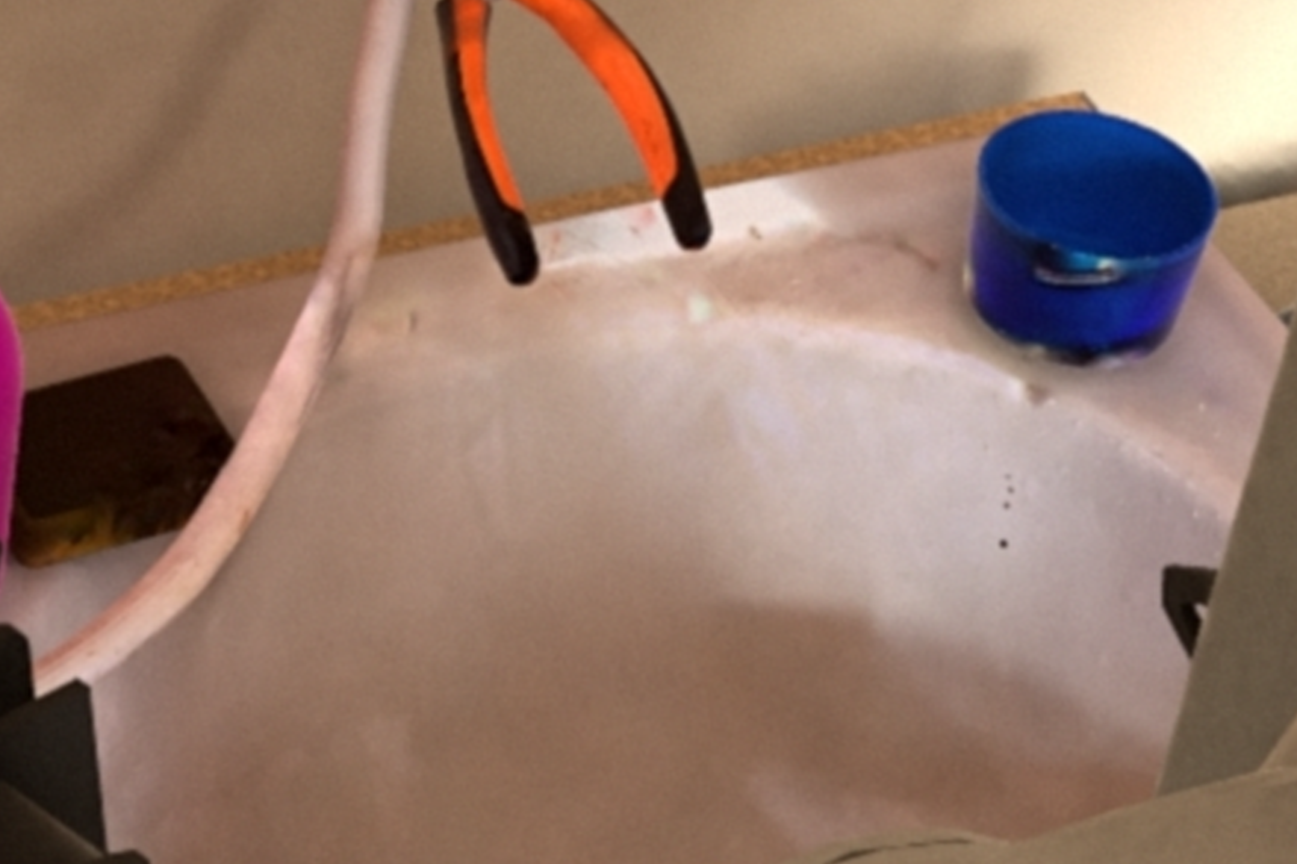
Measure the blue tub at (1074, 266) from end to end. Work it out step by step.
Real size: about 9.0 cm
Edge pixels: (972, 202), (1193, 275)
Size in the image = sqrt((1193 - 972)^2 + (275 - 202)^2) = 233 px
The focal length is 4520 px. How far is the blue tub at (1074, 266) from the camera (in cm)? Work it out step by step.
Depth = focal length * real size / size in the image = 4520 * 9.0 / 233 = 174.6 cm
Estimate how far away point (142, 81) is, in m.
1.74
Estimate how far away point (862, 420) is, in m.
1.82
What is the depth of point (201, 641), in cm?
176.4
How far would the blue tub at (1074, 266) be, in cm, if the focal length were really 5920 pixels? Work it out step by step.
Depth = focal length * real size / size in the image = 5920 * 9.0 / 233 = 228.7 cm
